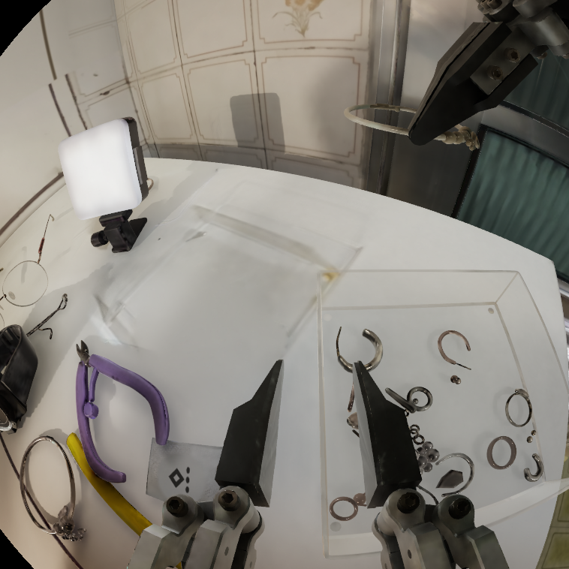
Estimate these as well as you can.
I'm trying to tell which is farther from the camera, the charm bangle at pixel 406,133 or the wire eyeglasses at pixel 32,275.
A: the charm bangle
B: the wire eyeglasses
B
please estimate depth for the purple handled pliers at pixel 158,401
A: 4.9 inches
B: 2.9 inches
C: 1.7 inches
A
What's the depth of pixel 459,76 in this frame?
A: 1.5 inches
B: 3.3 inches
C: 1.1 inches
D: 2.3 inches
D
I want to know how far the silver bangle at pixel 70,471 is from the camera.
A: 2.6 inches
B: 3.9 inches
B
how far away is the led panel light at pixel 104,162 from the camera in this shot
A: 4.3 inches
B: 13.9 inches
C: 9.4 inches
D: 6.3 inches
D
